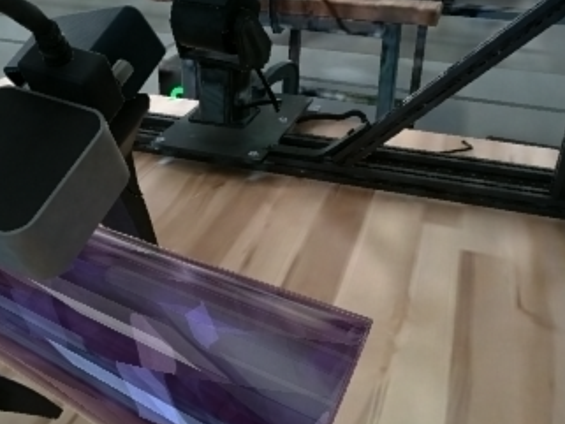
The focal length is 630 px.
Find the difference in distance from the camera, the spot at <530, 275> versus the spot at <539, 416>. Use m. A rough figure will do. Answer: 0.13
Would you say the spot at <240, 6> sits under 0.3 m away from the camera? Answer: no
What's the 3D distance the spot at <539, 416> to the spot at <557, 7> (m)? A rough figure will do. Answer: 0.33
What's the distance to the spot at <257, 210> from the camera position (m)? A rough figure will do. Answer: 0.60
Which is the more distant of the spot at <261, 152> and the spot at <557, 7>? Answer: spot at <261, 152>
